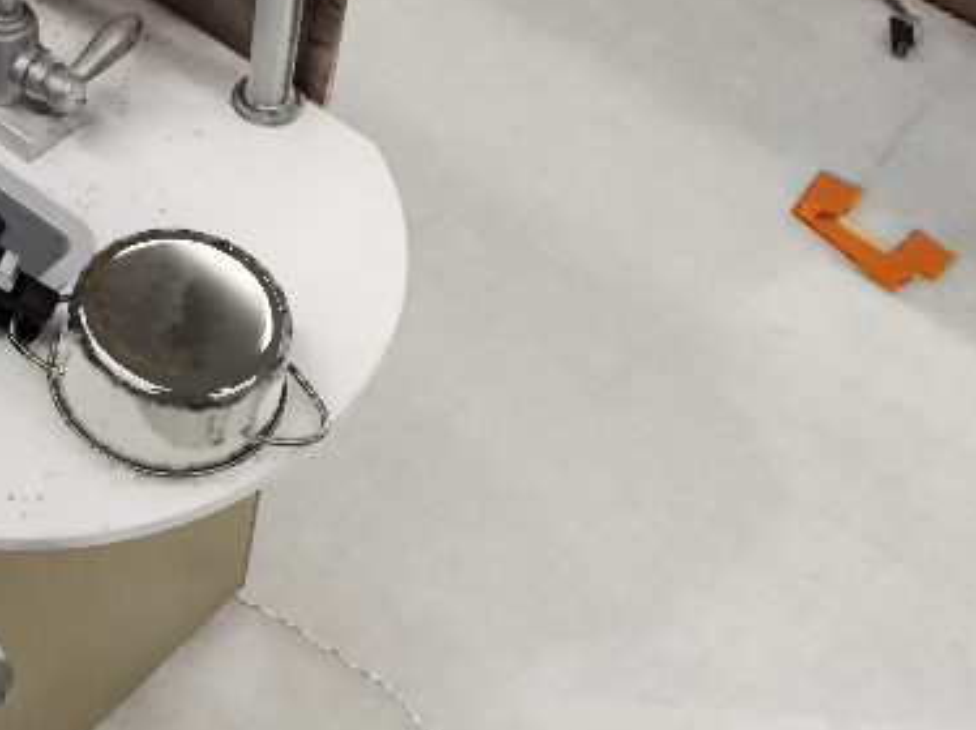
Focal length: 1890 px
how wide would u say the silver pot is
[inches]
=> It measures about 5.3 in.
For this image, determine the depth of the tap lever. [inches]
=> It's roughly 42.7 in from the lens.
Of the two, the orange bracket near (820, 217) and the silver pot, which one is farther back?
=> The orange bracket is the farther one.
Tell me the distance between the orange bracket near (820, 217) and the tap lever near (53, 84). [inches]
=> They're about 43.0 in apart.
